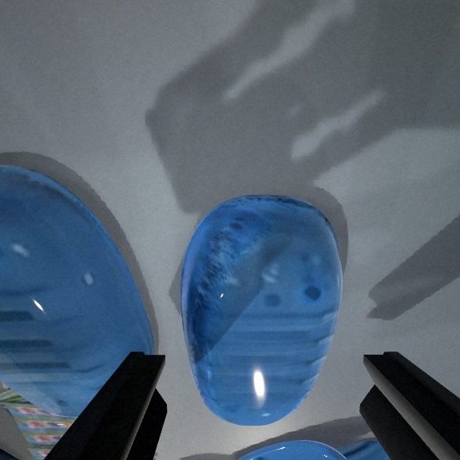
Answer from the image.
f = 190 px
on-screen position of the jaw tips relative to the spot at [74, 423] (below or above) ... Above.
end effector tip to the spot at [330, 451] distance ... 11.0 centimetres.
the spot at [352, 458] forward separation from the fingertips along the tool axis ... 5.0 centimetres.
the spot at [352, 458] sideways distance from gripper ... Right: 7.7 centimetres.
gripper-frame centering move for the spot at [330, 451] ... Right: 5.2 centimetres; down: 9.0 centimetres.
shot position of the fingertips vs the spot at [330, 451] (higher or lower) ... Higher.
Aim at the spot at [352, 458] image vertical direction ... Down.
